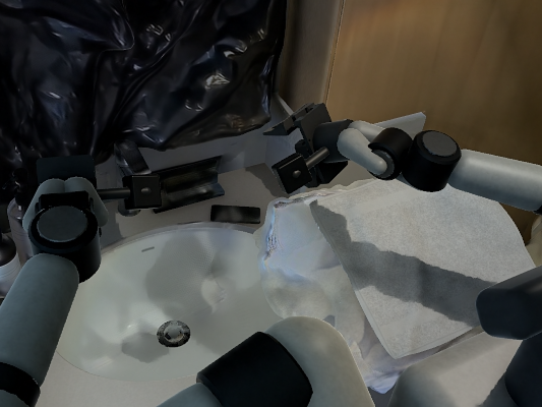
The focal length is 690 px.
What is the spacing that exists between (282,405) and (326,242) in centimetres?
61.6

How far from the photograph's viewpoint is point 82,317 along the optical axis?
3.882ft

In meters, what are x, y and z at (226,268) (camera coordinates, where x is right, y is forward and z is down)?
(-0.084, 1.302, 0.122)

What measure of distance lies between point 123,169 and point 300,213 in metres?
0.313

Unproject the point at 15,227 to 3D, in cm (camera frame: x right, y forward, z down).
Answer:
(-40.1, 109.3, 3.8)

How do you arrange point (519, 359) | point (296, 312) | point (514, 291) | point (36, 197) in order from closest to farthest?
1. point (514, 291)
2. point (519, 359)
3. point (36, 197)
4. point (296, 312)

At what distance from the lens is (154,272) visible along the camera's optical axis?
4.191ft

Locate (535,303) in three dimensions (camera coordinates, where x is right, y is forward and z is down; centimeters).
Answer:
(16.6, 42.7, 6.3)

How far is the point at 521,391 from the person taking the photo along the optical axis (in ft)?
1.723

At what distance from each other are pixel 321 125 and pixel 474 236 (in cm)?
33.5

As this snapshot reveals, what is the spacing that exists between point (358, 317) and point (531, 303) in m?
0.592

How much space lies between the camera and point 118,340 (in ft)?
3.986

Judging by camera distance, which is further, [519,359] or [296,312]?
[296,312]

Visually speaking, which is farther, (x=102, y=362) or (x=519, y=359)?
(x=102, y=362)

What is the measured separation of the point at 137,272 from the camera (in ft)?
4.136

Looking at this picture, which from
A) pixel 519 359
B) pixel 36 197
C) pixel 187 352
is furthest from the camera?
pixel 187 352

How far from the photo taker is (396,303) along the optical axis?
1.015 meters

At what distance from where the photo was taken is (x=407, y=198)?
3.639 ft

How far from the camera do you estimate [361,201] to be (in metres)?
1.087

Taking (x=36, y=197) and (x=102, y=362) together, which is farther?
(x=102, y=362)

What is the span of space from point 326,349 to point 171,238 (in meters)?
0.782

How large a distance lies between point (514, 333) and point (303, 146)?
57.0cm

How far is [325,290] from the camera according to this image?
1093 millimetres
